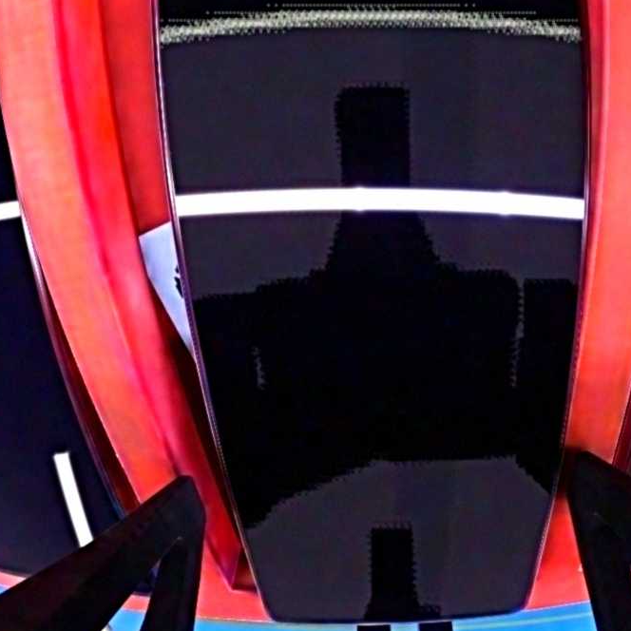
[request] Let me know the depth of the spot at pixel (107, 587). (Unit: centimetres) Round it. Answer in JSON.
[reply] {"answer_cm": 7}
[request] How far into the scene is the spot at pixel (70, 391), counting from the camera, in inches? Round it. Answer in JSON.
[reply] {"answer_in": 4}
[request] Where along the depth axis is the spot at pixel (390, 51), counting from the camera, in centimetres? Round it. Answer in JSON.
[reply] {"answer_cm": 7}
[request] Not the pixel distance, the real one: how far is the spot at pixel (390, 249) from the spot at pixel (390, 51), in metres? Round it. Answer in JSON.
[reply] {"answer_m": 0.03}
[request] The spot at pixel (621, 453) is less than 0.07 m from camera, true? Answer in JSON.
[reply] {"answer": false}
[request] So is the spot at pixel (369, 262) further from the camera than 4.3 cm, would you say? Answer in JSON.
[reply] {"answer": true}
